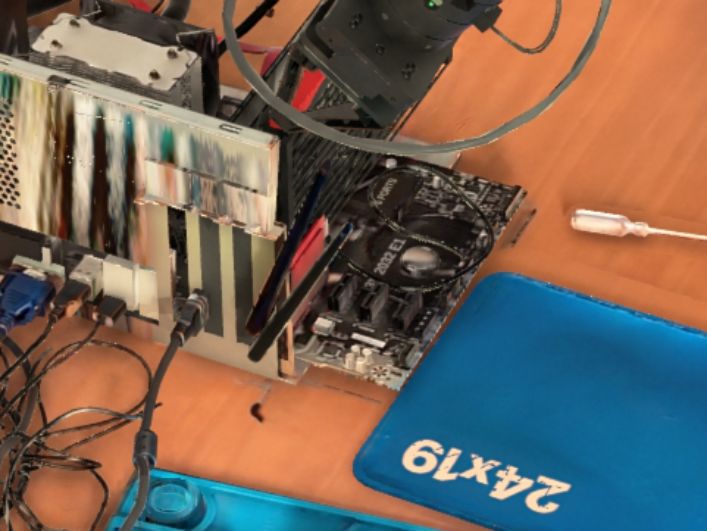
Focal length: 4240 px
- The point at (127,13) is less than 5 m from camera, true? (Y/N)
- Y.
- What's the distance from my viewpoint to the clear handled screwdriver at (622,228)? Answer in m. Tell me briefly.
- Maybe 2.51 m.
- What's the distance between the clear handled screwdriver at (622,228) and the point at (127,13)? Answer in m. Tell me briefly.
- My estimate is 0.32 m.
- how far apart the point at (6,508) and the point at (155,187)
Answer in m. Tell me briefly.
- roughly 0.21 m
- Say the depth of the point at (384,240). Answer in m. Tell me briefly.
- The camera is 2.50 m from the point at (384,240).
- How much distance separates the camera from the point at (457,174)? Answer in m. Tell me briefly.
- 2.54 m.
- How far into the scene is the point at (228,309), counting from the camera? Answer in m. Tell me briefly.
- Looks like 2.41 m.
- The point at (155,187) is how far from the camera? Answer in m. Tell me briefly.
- Roughly 2.37 m from the viewpoint.
